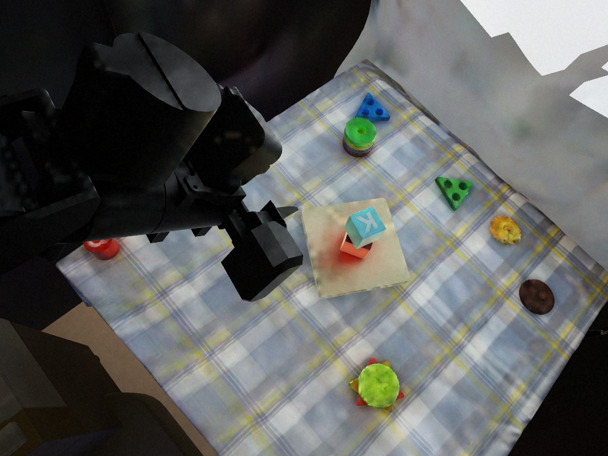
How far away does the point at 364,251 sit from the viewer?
439 millimetres

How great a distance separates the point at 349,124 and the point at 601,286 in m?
0.405

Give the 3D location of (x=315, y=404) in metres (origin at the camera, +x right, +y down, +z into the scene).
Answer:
(0.013, 0.193, 0.441)

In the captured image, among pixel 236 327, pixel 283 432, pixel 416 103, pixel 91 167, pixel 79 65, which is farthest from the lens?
pixel 416 103

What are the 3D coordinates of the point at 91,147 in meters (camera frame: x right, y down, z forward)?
(-0.109, -0.041, 0.208)

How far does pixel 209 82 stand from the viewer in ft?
0.739

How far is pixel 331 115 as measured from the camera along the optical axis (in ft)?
1.961

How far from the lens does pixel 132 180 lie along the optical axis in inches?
8.66

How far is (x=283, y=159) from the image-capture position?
22.03 inches

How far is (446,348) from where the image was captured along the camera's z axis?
1.574ft

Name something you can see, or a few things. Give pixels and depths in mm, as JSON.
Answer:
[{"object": "blue triangle", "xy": [370, 98], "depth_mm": 608}, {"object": "light green disc", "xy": [376, 388], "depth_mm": 432}, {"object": "dark brown round cookie", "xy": [531, 297], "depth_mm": 510}, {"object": "blue block", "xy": [359, 226], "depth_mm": 409}, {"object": "tart", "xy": [502, 226], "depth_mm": 546}, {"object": "green triangle", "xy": [450, 181], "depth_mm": 564}]

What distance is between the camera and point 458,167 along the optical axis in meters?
0.585

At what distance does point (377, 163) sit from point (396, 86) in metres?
0.151

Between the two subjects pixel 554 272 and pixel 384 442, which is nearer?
pixel 384 442

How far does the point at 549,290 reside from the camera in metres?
0.517

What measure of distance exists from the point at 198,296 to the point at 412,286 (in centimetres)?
26.2

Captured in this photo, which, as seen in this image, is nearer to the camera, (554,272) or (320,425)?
(320,425)

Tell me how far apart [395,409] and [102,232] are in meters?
0.361
